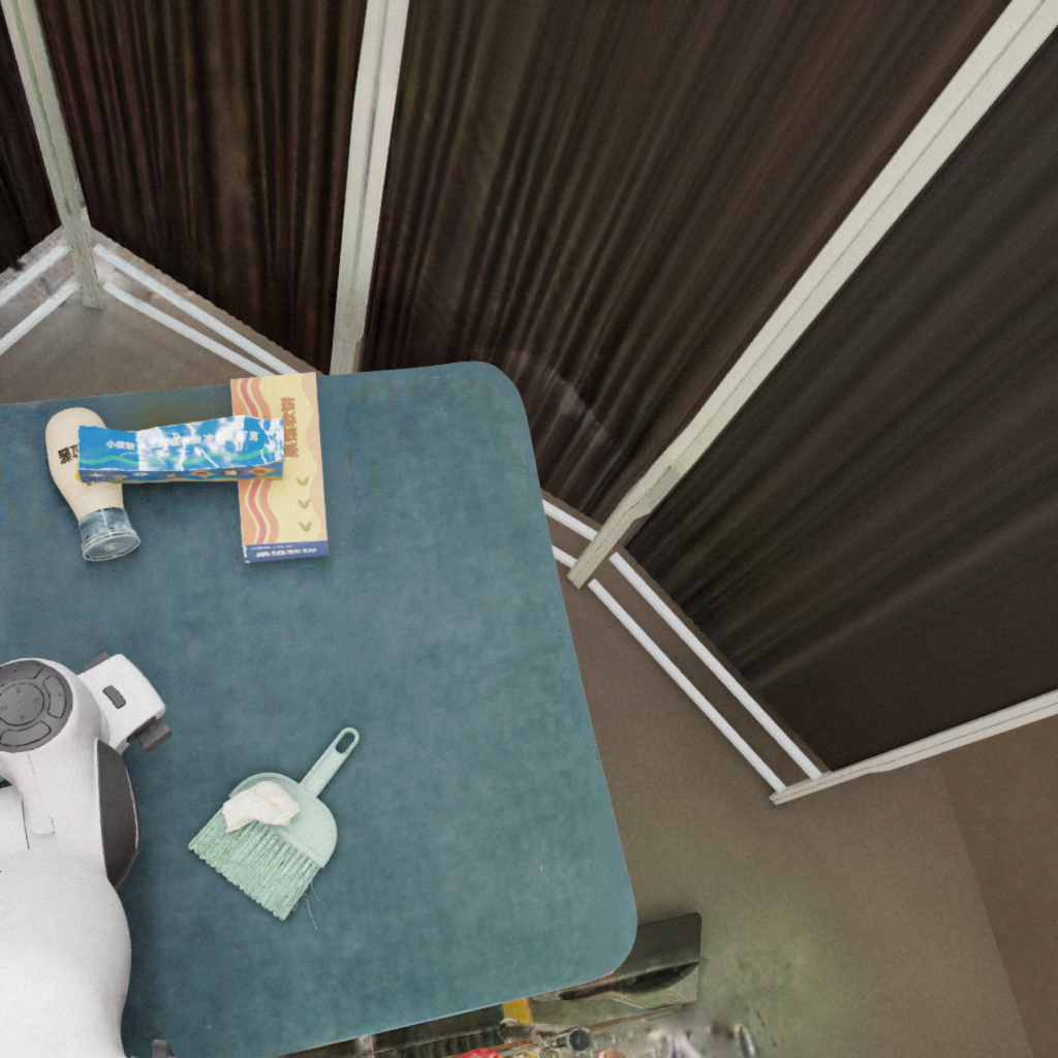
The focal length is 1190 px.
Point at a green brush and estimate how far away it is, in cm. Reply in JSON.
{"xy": [315, 817], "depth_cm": 119.8}
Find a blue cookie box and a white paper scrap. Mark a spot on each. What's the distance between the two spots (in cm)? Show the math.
Blue cookie box: pixel (247, 445), depth ≈ 122.8 cm
White paper scrap: pixel (244, 810), depth ≈ 116.7 cm
Gap across the image ≈ 36.3 cm
Depth gap = 122.8 − 116.7 = 6.1 cm
Distance = √(gap across the image² + depth gap²) = √(36.3² + 6.1²) = 36.8 cm
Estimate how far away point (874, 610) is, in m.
1.502
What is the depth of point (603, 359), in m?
1.524
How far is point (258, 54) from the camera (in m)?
1.342
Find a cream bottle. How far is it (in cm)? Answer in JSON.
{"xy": [109, 493], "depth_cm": 122.9}
